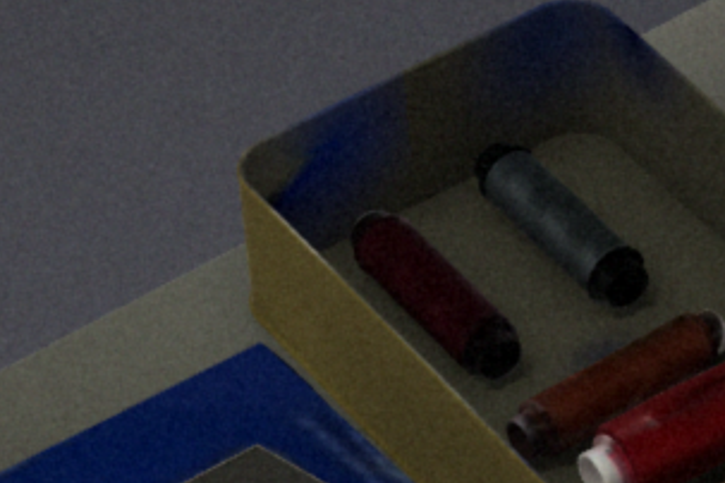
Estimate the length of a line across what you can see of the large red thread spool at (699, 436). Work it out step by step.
Actual size ≈ 2.1 cm
Endpoints: (674, 386), (715, 467)
Size in pixels = √((715 - 674)² + (467 - 386)²) = 91 px
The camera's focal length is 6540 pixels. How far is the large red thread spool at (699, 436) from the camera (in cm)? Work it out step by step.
Depth = focal length × actual size / size in pixels = 6540 × 2.1 / 91 = 150.9 cm
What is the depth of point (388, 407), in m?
1.559
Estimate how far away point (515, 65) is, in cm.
162.7
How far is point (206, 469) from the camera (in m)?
1.521
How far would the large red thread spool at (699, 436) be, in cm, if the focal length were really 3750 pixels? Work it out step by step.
Depth = focal length × actual size / size in pixels = 3750 × 2.1 / 91 = 86.5 cm
